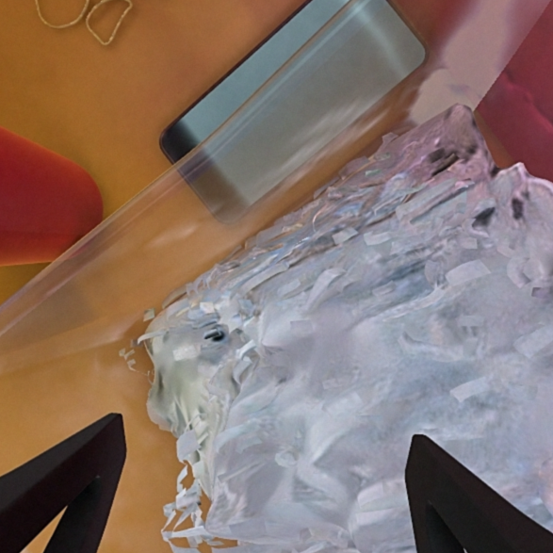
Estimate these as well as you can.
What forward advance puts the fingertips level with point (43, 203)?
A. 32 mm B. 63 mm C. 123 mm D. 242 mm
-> C
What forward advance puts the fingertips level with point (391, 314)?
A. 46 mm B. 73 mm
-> B
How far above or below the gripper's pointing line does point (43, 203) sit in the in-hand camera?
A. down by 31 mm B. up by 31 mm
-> B
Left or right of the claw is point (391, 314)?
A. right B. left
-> A
